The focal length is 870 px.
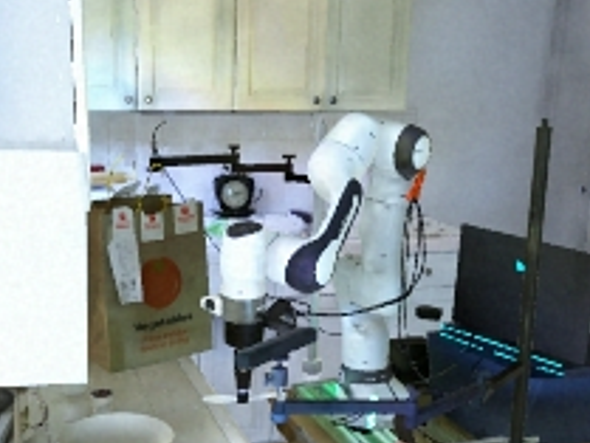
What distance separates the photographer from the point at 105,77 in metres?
3.353

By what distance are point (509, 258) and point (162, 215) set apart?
0.829m

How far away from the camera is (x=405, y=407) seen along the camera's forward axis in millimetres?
1474

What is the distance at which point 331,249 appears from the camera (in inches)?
64.74

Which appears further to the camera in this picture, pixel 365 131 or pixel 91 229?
pixel 91 229

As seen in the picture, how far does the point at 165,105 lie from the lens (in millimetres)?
3448

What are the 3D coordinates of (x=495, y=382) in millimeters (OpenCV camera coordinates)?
(402, 324, 1734)

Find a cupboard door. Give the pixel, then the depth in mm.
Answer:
(165, 63), 3419 mm

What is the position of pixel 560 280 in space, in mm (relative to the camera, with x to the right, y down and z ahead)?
(598, 136, 1978)

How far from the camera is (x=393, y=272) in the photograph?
1929 mm

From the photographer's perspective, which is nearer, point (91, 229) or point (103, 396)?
point (103, 396)

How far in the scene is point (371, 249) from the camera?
195.6cm

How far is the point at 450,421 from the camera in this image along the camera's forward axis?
7.089 feet

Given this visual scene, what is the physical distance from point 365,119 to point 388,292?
376mm

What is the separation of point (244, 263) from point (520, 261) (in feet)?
2.563

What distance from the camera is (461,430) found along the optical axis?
6.930ft

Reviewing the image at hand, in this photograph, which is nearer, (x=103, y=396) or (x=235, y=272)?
(x=235, y=272)

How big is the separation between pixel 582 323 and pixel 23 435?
1.213 metres
